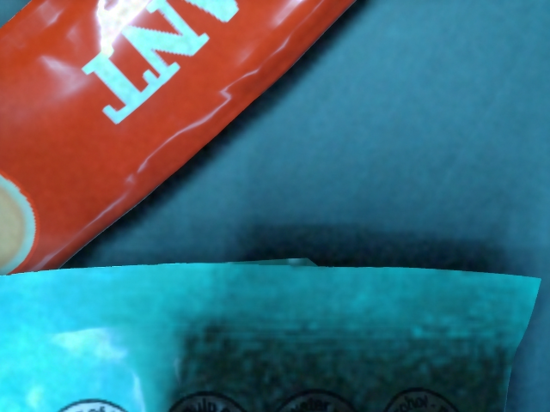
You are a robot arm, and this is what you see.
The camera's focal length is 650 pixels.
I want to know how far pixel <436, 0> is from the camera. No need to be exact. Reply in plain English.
Pixel <436, 0> sits 9 centimeters from the camera.
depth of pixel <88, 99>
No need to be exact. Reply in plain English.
The z-distance from the camera to pixel <88, 99> is 8 centimeters.
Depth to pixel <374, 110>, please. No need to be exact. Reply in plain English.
Measured from the camera, pixel <374, 110> is 10 centimeters away.
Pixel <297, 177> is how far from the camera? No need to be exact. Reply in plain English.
Pixel <297, 177> sits 10 centimeters from the camera.
